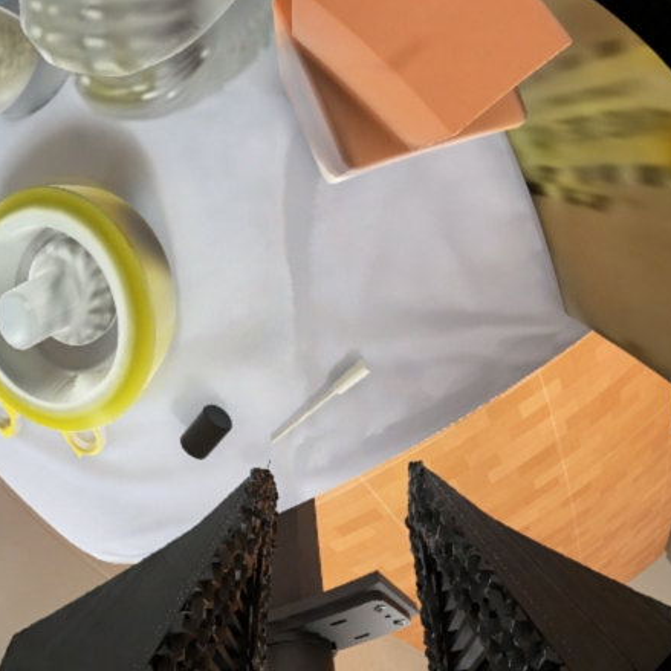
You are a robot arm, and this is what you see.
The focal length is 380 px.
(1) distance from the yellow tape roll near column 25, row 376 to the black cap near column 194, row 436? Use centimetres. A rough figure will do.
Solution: 10 centimetres.
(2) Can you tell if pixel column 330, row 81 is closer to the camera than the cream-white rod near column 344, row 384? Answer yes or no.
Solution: Yes.
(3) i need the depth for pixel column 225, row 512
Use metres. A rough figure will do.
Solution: 0.07 metres.
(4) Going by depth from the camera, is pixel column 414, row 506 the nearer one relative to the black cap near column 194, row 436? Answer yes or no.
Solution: Yes.
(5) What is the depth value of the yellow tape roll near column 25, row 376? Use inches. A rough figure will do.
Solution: 6 inches.
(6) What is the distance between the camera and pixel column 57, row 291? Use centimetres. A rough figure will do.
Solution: 12 centimetres.
